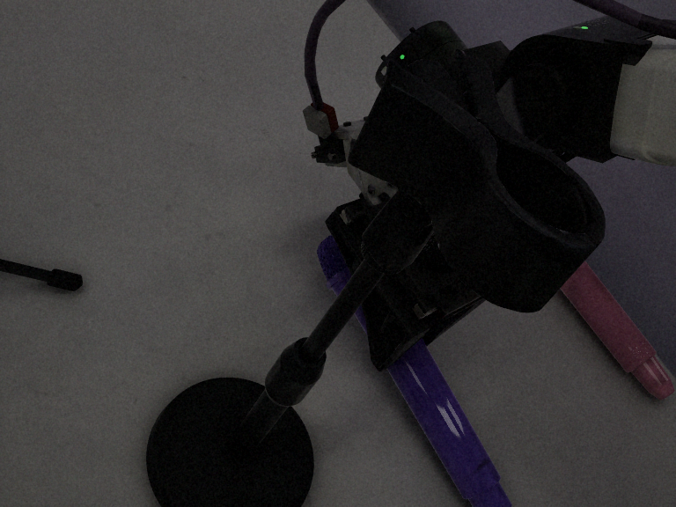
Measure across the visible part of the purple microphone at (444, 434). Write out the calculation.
Actual span ≈ 3.2 cm
Opposite edges: (430, 442), (469, 420)
Apparent span = sqrt((469 - 430)^2 + (442 - 420)^2) = 45 px
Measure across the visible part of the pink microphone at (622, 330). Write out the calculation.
Actual span ≈ 3.2 cm
Opposite edges: (604, 345), (633, 323)
Apparent span = sqrt((633 - 604)^2 + (345 - 323)^2) = 36 px
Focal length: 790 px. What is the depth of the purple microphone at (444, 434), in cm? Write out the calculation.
Depth = focal length * actual span / apparent span = 790 * 3.2 / 45 = 56.2 cm
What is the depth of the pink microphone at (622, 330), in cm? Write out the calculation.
Depth = focal length * actual span / apparent span = 790 * 3.2 / 36 = 70.2 cm
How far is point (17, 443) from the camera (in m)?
0.48
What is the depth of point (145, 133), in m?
0.66
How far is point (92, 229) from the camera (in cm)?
58.9
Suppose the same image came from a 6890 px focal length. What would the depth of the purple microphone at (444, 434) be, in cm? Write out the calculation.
Depth = focal length * actual span / apparent span = 6890 * 3.2 / 45 = 490.0 cm
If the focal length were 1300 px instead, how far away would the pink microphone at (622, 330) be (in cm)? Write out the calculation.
Depth = focal length * actual span / apparent span = 1300 * 3.2 / 36 = 115.6 cm
